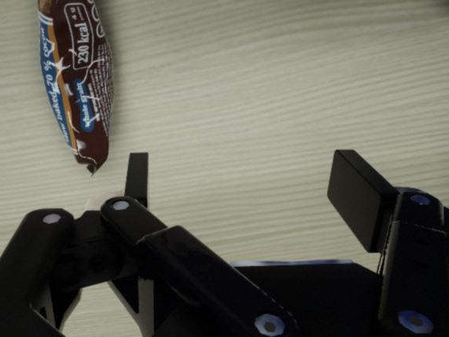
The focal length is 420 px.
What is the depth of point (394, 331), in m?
0.07
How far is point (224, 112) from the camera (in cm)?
26.8
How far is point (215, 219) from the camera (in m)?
0.30
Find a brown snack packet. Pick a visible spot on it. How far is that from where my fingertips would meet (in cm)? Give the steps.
Where the fingertips would meet: at (236, 165), depth: about 17.2 cm
Brown snack packet: at (82, 103), depth: about 24.5 cm
Ahead = object depth - fingertip depth = 24.5 - 17.2 = 7.3 cm
Right of the fingertips: about -7.7 cm
Down from the fingertips: about -3.6 cm
Total distance = sqrt(ahead^2 + right^2 + down^2) = sqrt(7.3^2 + (-7.7)^2 + (-3.6)^2) = 11.2 cm
